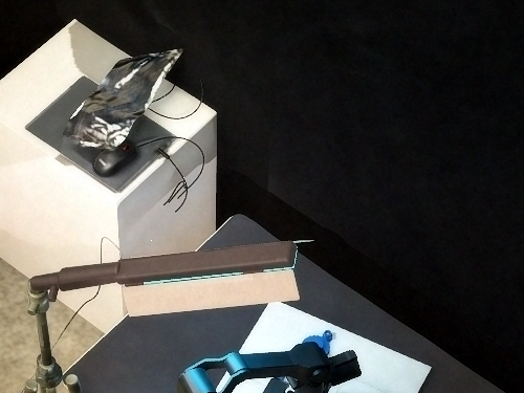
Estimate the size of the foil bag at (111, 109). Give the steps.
Actual span ≈ 29.0 cm
Opposite edges: (84, 144), (158, 52)
Apparent span = sqrt((158 - 84)^2 + (144 - 52)^2) = 118 px
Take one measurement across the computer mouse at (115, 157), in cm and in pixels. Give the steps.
Actual span ≈ 11.1 cm
Opposite edges: (94, 165), (136, 150)
Apparent span = sqrt((136 - 94)^2 + (165 - 150)^2) = 45 px
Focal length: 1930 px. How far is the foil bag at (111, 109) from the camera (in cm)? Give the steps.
Distance = focal length * actual span / apparent span = 1930 * 29.0 / 118 = 474.3 cm
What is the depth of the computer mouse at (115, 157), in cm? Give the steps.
Distance = focal length * actual span / apparent span = 1930 * 11.1 / 45 = 476.1 cm
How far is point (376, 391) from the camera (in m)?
4.082
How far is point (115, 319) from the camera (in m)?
5.129
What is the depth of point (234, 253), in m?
3.473
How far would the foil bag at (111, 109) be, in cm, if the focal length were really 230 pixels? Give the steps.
Distance = focal length * actual span / apparent span = 230 * 29.0 / 118 = 56.5 cm
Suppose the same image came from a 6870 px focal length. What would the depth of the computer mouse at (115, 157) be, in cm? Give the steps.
Distance = focal length * actual span / apparent span = 6870 * 11.1 / 45 = 1694.6 cm
